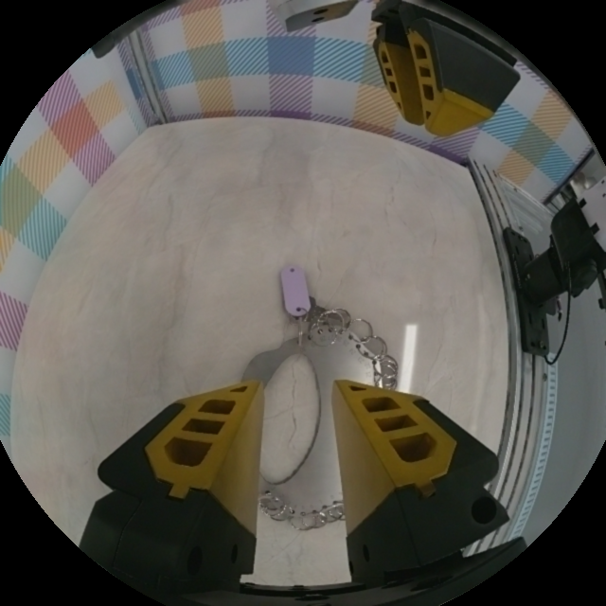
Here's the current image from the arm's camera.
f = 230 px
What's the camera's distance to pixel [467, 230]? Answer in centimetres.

24.7 centimetres

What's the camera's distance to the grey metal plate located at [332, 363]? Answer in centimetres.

18.0 centimetres

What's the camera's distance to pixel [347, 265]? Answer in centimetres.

21.6 centimetres

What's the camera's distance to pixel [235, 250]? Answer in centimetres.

21.8 centimetres

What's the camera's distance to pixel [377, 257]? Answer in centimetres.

22.1 centimetres

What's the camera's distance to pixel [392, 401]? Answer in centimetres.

6.5 centimetres

